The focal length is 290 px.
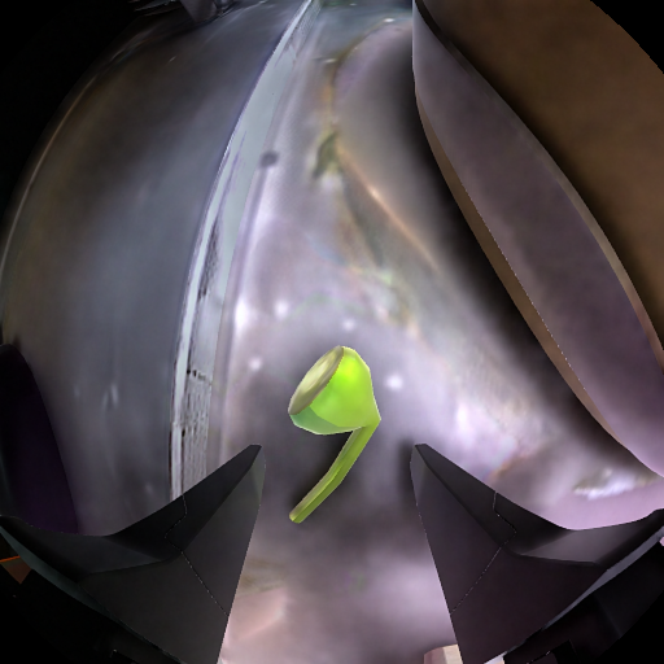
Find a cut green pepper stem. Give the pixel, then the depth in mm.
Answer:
(330, 398), 79 mm

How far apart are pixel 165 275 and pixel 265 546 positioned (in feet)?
0.417

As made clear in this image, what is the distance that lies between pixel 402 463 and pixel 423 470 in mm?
28

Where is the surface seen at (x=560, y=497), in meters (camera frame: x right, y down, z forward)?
(0.102, 0.073, 0.085)

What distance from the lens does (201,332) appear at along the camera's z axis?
0.109 meters

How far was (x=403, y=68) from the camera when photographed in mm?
121

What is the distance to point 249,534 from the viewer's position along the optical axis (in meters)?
0.068

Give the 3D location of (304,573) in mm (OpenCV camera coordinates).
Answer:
(-13, 113, 102)

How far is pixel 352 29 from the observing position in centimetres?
13.4

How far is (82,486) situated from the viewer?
101 millimetres

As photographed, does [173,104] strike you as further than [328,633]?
Yes

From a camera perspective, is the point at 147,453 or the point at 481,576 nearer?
the point at 481,576

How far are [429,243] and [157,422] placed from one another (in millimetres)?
128

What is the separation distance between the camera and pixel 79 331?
4.27 inches

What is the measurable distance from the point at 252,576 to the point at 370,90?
0.880 ft

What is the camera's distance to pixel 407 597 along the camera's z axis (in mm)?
92

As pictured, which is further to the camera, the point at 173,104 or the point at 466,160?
the point at 173,104

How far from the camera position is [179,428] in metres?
0.098
